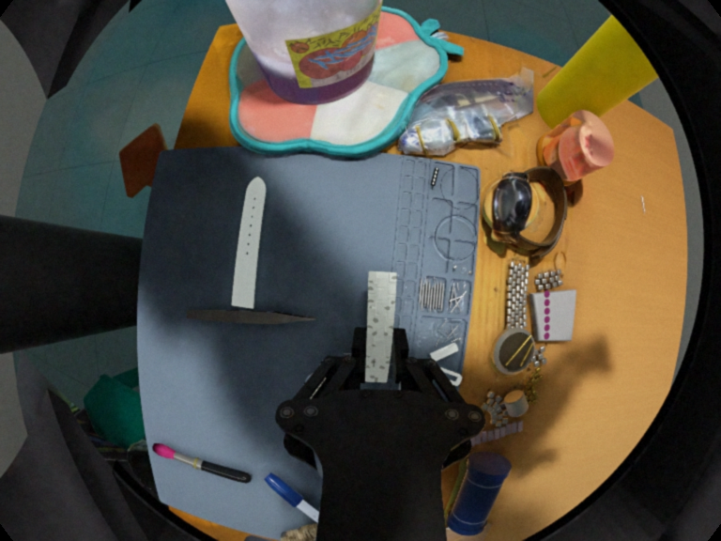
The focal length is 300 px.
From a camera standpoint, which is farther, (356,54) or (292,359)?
(292,359)

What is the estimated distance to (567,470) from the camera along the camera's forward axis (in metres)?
0.213

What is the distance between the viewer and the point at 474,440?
0.695 ft

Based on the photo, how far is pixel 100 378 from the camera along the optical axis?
0.548 metres

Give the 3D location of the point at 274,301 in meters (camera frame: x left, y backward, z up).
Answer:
(0.064, -0.219, -0.023)

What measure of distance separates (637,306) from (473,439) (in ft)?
0.701

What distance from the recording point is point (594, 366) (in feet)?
0.706

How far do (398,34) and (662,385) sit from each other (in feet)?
1.553

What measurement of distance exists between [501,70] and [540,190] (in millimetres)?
121

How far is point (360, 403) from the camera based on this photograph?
123 mm

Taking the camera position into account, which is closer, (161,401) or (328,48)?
(328,48)

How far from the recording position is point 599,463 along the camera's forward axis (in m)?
0.212

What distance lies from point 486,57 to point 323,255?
0.241 metres

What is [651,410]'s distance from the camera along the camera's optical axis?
8.34 inches

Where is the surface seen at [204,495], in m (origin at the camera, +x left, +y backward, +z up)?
(0.157, -0.217, -0.226)

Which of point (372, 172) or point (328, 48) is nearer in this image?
point (328, 48)

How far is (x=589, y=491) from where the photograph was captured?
212 mm
